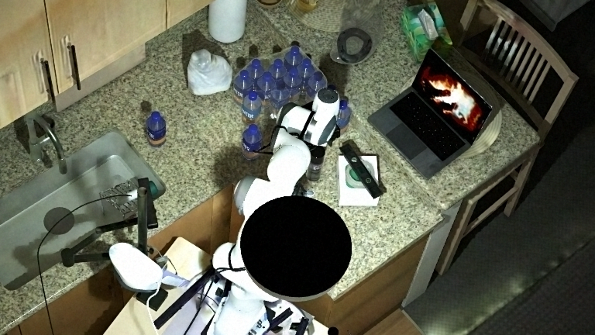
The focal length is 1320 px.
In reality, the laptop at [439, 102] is 34 cm wide.
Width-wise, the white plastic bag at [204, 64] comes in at 17 cm.
